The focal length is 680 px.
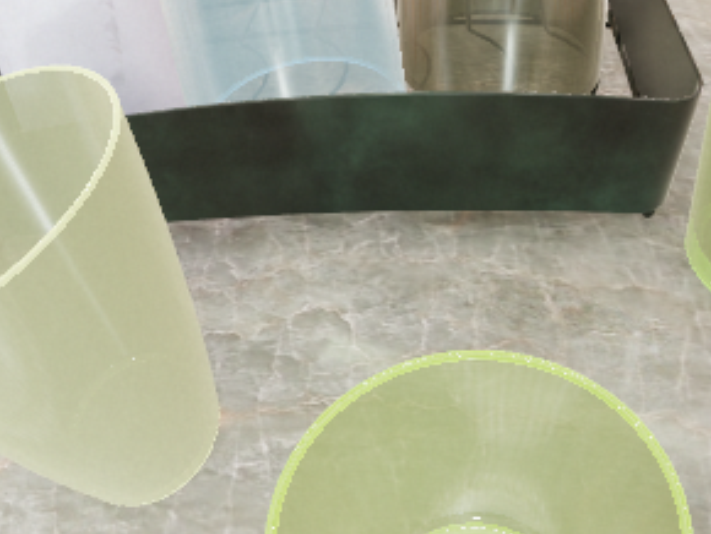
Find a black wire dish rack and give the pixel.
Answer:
(516, 128)

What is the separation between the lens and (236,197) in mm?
230

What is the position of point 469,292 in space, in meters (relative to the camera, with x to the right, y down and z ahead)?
(0.039, 0.009, 0.234)

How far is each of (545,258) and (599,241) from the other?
23 millimetres

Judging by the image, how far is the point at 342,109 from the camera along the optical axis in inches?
7.77

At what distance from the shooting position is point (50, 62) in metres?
0.232

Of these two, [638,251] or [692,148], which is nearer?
[638,251]

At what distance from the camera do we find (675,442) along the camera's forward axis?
18.8 cm

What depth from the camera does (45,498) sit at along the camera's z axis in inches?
8.11

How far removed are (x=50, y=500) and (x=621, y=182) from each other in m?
0.215

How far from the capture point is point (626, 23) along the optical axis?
27.6cm

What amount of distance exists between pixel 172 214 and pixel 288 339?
0.061 metres

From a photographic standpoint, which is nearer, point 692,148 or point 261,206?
point 261,206

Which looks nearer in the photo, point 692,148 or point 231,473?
point 231,473

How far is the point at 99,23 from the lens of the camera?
0.229 meters

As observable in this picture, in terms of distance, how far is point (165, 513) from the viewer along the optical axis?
197mm

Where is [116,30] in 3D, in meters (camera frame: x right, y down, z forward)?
(-0.090, -0.088, 0.235)

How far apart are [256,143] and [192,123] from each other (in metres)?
0.021
